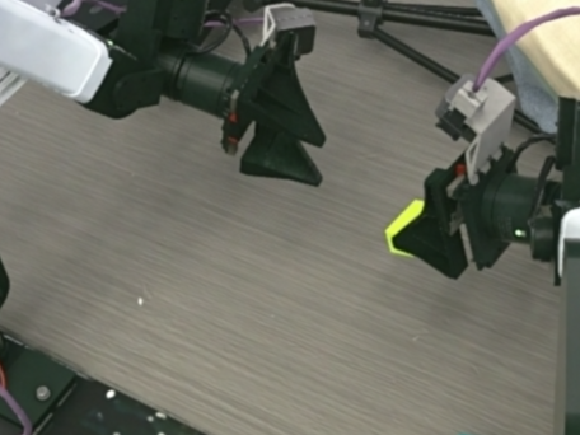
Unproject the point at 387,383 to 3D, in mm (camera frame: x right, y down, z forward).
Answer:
(92, 156, 1086)

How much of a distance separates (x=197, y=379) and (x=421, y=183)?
0.332 meters

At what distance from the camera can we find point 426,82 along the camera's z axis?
1.353 m

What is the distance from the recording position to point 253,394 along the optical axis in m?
1.090

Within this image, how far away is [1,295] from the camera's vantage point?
104.0 cm

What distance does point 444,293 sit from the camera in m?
1.150

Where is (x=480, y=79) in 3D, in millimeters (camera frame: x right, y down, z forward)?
(145, -105, 876)

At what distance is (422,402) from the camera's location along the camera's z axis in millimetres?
1070

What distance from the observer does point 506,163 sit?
3.150ft

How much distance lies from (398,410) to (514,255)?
0.717 ft

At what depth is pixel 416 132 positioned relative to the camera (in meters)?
1.300

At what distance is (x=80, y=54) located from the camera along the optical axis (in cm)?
97.9

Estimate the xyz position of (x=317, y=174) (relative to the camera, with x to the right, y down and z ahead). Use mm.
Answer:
(26, -40, 1076)

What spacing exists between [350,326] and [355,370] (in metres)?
0.052

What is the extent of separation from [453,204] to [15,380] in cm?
45.3

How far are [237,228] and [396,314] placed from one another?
7.98 inches

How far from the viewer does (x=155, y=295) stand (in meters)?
1.177

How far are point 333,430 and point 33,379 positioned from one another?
0.942 ft
